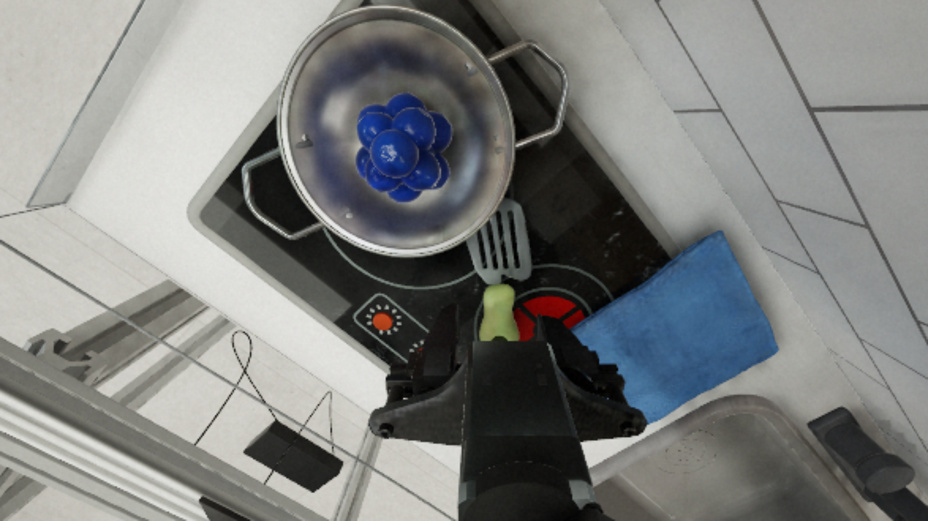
Exercise: find the lateral displacement from the fingertips to the blue cloth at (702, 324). Answer in millimetres. Digits only. Use signs: + is right.
122
Exercise: find the lateral displacement from the fingertips to the surface at (388, 318). Answer in millimetres. Digits only. Positive means right.
-67
Exercise: find the lateral displacement from the fingertips to the surface at (506, 70). Answer in millimetres. Digits only. Count right as positive.
2
How far ahead of the fingertips is the blue cloth, measured along the gripper's pointing direction? Answer in millimetres. Digits only.
11
Tell me whether the jaws would still fall short of the surface at (506, 70) once pushed 10 millimeters along their axis. Reply YES or NO.
YES
in gripper-cam coordinates, is the surface at (506, 70) an up move or a down move?
up
How much up or down, in gripper terms, separates the jaws' aim from the blue cloth? Answer in millimetres. Digits only. Count up as positive.
-10
